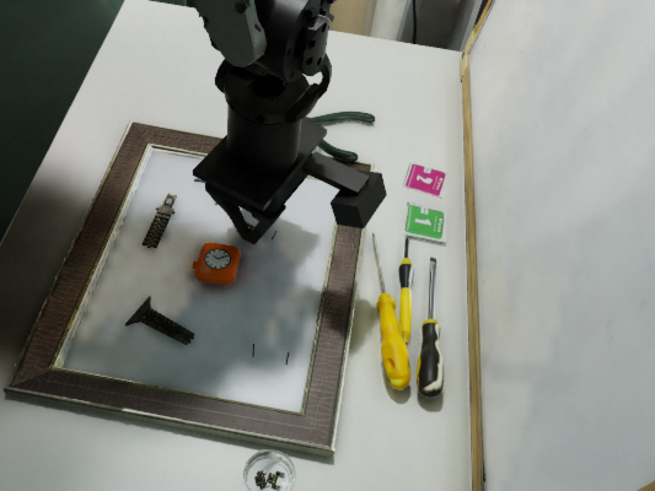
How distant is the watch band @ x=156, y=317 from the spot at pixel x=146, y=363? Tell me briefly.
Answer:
Close to 0.04 metres.
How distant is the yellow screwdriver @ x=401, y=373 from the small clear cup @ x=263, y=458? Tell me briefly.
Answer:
Close to 0.13 metres.
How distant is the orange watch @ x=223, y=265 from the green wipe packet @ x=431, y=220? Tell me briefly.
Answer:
Close to 0.21 metres.
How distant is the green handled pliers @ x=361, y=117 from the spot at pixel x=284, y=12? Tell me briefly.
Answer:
Close to 0.33 metres.
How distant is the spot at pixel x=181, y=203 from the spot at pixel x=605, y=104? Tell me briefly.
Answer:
Close to 0.38 metres.
